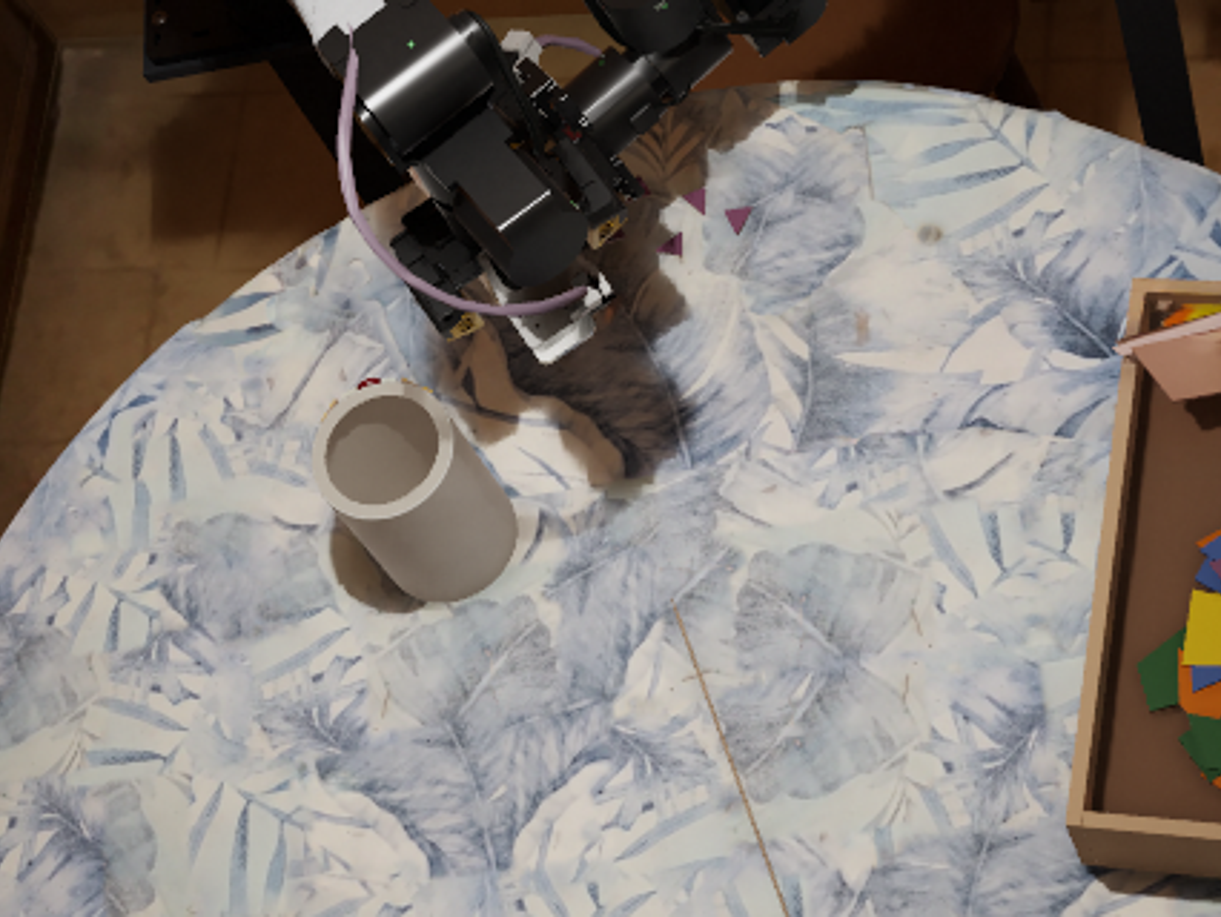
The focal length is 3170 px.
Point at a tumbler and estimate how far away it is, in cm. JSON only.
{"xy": [396, 454], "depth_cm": 212.6}
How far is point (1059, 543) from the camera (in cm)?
202.6
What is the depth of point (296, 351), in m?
2.25
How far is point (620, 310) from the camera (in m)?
2.19
